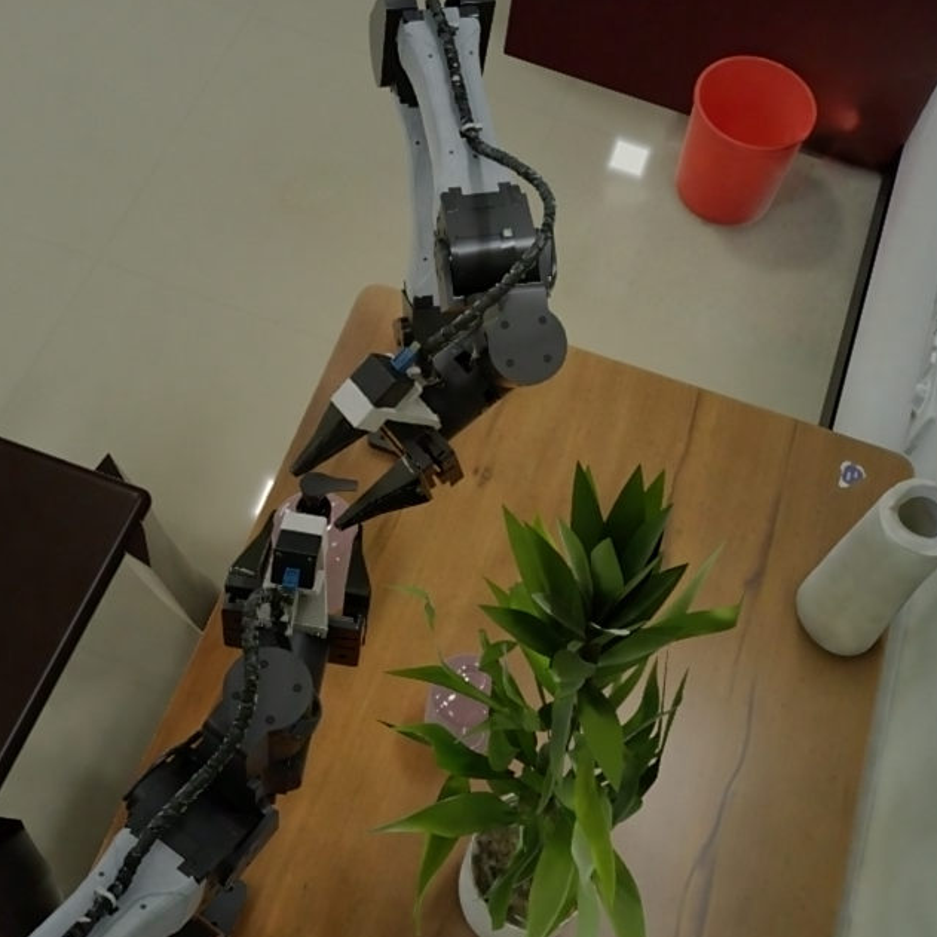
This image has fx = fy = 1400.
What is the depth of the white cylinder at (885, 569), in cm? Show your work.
True size ~ 7.6 cm
Opposite edges: (846, 534), (913, 594)
Apparent size = sqrt((913 - 846)**2 + (594 - 534)**2) = 90 px
Depth = focal length * true size / apparent size = 1400 * 7.6 / 90 = 118.2 cm
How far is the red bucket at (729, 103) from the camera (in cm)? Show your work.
True size ~ 29.1 cm
Opposite edges: (698, 218), (775, 62)
Apparent size = sqrt((775 - 698)**2 + (218 - 62)**2) = 174 px
Depth = focal length * true size / apparent size = 1400 * 29.1 / 174 = 234.1 cm
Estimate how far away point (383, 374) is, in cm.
94.8
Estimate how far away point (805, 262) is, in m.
2.45
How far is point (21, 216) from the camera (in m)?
2.32
